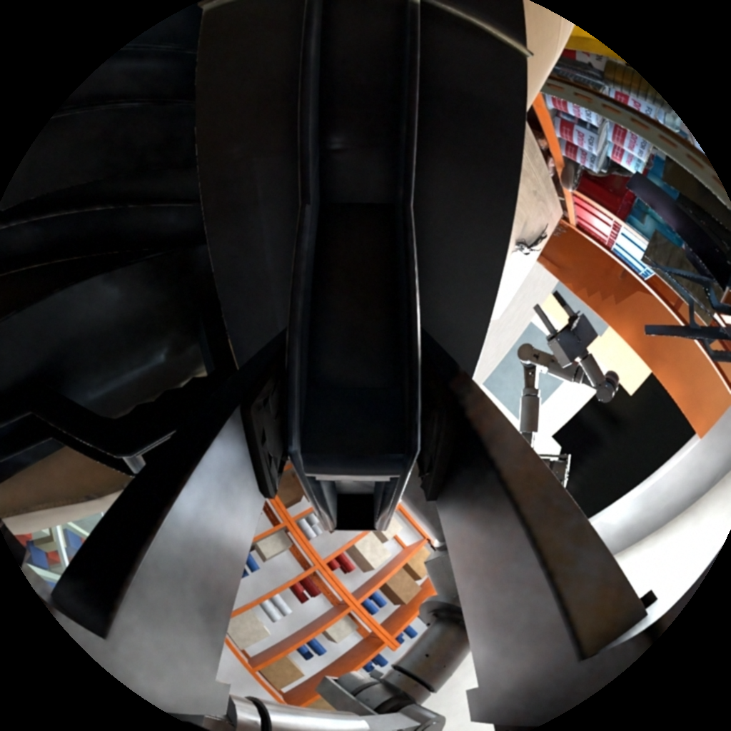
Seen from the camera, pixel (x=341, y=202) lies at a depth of 7.3 centimetres.
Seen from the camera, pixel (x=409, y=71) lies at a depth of 3.8 centimetres.
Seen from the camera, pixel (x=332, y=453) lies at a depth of 5.5 centimetres.
